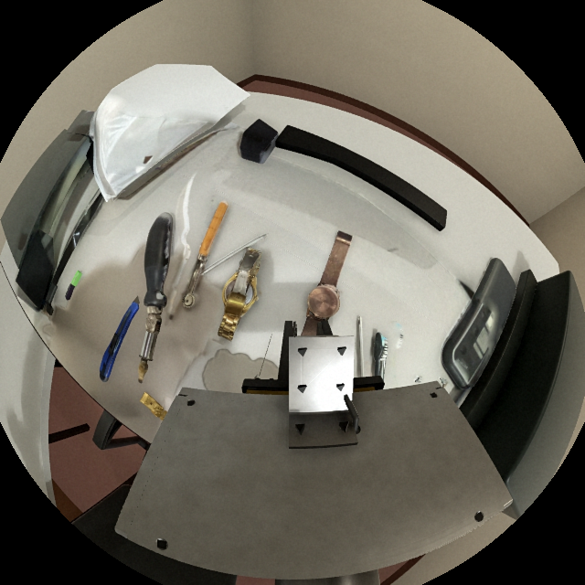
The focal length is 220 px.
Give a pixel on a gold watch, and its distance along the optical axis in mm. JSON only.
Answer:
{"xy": [235, 305], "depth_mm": 243}

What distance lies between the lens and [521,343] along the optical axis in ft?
0.736

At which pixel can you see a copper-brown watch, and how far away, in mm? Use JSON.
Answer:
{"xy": [320, 307], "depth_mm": 251}

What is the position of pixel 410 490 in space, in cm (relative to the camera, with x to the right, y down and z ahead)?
(4.1, 6.9, 4.6)

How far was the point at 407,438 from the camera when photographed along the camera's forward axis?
69 mm

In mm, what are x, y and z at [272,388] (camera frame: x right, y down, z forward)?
(-10, 50, 108)

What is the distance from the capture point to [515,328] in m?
0.237

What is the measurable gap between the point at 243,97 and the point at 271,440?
1.572 feet

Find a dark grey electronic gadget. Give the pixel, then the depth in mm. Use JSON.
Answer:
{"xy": [482, 319], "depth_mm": 249}

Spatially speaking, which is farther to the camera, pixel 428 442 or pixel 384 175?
pixel 384 175

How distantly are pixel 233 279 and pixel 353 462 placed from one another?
8.87 inches

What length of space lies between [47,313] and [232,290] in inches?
14.67

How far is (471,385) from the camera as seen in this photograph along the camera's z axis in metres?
0.226

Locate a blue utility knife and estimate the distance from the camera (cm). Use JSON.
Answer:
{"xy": [115, 347], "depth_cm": 21.9}

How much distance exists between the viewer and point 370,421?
80 millimetres

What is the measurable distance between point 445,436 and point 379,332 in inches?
7.30

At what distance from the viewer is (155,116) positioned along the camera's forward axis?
0.192 m

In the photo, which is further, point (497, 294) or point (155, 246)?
point (497, 294)

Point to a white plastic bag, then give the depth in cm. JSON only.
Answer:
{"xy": [170, 111], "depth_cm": 20.6}

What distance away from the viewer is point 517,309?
0.250 meters

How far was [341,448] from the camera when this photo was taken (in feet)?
0.227

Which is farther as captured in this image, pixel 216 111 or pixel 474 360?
pixel 216 111
